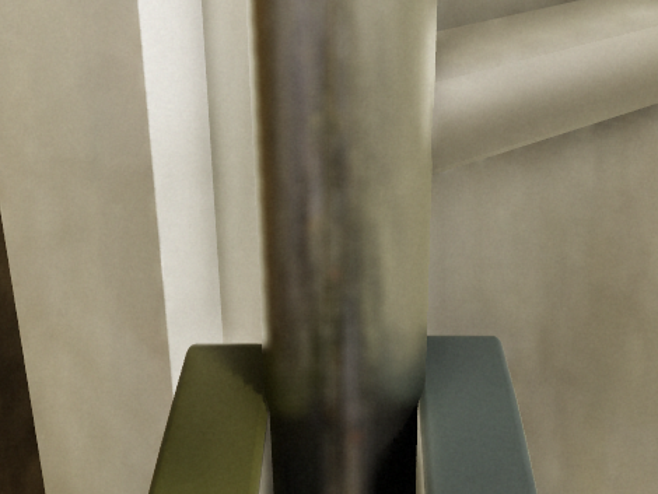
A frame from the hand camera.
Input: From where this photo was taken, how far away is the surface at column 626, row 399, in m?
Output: 0.102 m or so.
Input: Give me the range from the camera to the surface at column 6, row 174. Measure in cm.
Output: 20.5 cm from the camera.
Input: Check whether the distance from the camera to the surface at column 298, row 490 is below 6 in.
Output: Yes.
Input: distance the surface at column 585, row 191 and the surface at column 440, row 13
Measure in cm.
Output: Looks like 2.4 cm.
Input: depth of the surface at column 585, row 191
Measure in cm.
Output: The surface at column 585, row 191 sits about 9.9 cm away.
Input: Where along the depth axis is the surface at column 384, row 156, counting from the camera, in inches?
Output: Depth: 2.6 in.
